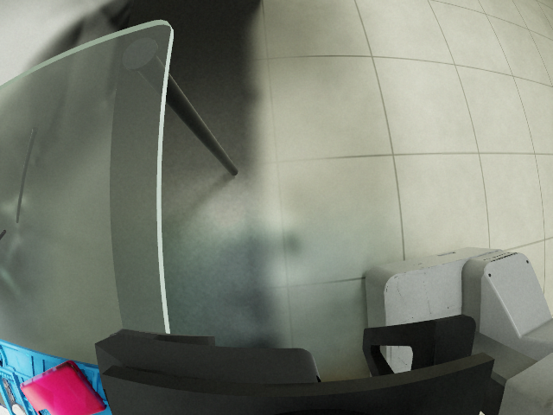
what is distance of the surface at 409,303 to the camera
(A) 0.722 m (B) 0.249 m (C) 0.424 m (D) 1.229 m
A
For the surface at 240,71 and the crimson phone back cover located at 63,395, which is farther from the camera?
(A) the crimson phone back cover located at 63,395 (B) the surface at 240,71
B
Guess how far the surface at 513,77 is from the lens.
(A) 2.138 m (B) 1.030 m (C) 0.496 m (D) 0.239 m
B
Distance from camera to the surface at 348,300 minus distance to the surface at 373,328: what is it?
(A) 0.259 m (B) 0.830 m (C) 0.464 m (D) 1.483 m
B
